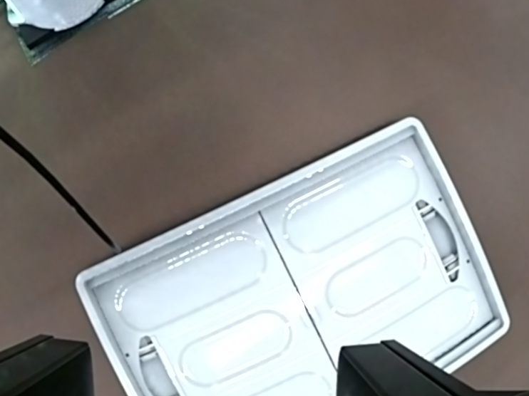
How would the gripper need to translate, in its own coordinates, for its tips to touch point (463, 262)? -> right 267mm, up 1mm, forward 328mm
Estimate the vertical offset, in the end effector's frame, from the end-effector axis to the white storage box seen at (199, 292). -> down 21mm
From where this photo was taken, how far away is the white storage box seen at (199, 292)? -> 420mm
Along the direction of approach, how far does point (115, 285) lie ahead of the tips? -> 323mm
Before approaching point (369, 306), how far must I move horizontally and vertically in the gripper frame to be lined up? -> right 148mm, down 41mm
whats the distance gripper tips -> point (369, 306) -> 362mm
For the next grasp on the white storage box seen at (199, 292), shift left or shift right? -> left
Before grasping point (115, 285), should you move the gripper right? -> no
